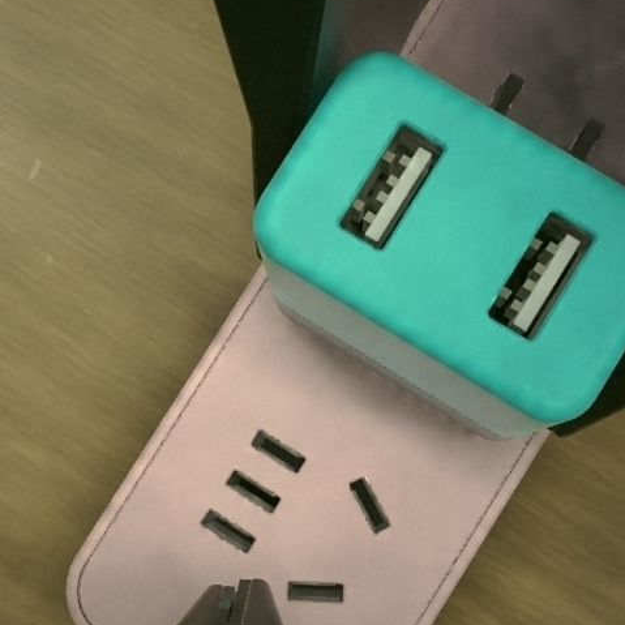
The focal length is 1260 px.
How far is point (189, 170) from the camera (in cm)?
20.2
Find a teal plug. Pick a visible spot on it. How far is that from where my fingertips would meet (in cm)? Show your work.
Where the fingertips would meet: at (230, 566), depth ≈ 14.1 cm
Teal plug: at (493, 266), depth ≈ 12.7 cm
Forward = object depth − fingertip depth = 12.7 − 14.1 = -1.4 cm
Right of the fingertips ≈ 2.7 cm
Down from the fingertips ≈ -3.3 cm
Straight-line distance = √(forward² + right² + down²) = √((-1.4)² + 2.7² + (-3.3)²) = 4.5 cm
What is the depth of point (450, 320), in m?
0.126
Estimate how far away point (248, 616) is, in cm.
12.7
